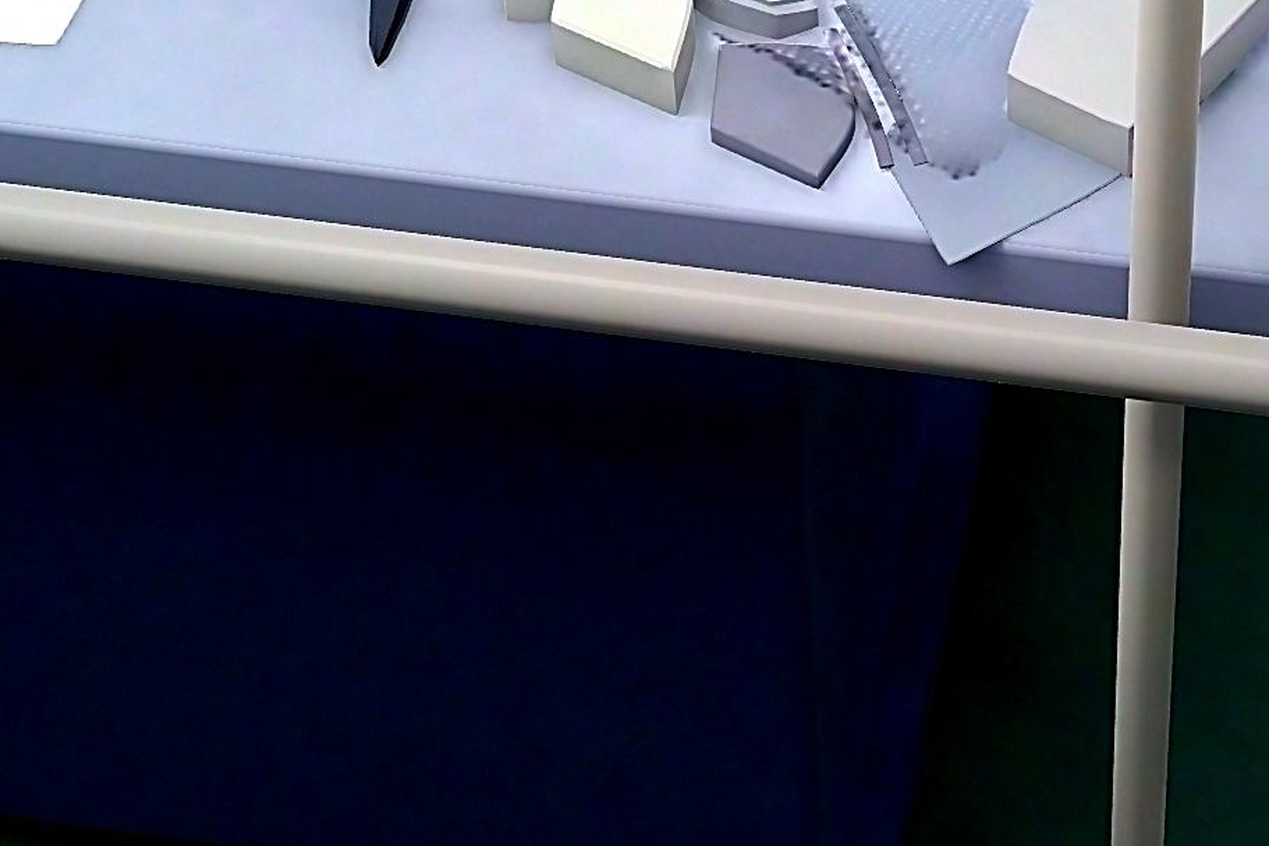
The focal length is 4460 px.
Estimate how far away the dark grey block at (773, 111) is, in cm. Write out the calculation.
Physical size ≈ 6.7 cm
Opposite edges: (711, 105), (855, 121)
Apparent size = √((855 - 711)² + (121 - 105)²) = 145 px
Distance from the camera = focal length · physical size / apparent size = 4460 · 6.7 / 145 = 206.1 cm
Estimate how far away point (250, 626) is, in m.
2.50
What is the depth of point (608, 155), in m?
2.08
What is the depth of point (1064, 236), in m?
2.04
